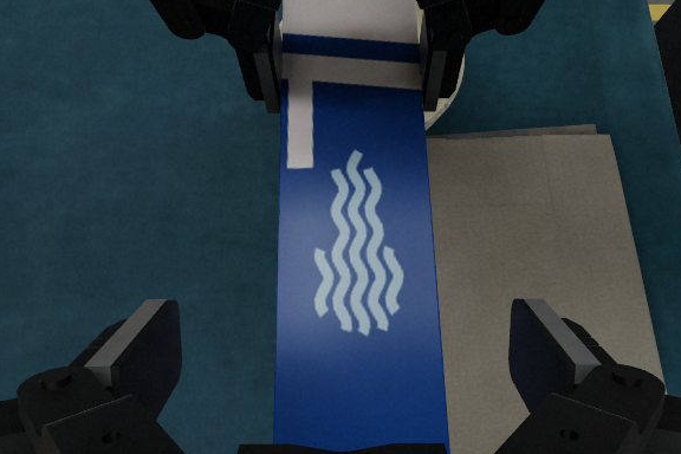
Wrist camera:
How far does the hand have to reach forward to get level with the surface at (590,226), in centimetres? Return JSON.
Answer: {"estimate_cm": 21.1}
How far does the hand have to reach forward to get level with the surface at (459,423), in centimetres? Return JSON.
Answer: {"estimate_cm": 15.1}
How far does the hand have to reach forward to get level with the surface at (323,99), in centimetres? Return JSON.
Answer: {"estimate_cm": 7.3}
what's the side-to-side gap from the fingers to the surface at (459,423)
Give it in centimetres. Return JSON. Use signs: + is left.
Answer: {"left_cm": -6.3}
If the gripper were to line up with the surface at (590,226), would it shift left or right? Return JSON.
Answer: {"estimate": "right"}
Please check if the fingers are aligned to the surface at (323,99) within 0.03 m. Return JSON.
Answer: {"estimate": false}
